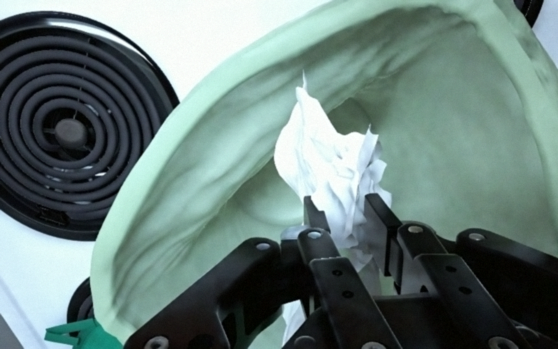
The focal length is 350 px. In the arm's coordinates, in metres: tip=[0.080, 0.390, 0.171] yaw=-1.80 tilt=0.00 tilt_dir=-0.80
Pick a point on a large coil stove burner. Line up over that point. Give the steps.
Large coil stove burner: at (65, 134)
Going straight down, the gripper lands at: (299, 128)
Error right in the picture ≈ -0.243 m
Error up in the picture ≈ 0.001 m
Picture right, in the arm's axes = (cos(yaw), sin(yaw)) = (cos(-1.80), sin(-1.80)) = (-0.227, -0.974)
Picture up, in the arm's axes = (-sin(yaw), cos(yaw)) = (0.974, -0.227)
Move = error right × picture right + error up × picture up = -0.243 × (-0.227, -0.974) + 0.001 × (0.974, -0.227) = (0.056, 0.236) m
New position = tip + move = (0.080, 0.390) + (0.056, 0.236) = (0.136, 0.626) m
Distance to move = √(0.056² + 0.236²) = 0.243 m
Lined up before moving (within 0.02 m)? 0.243 ≥ 0.02, so no
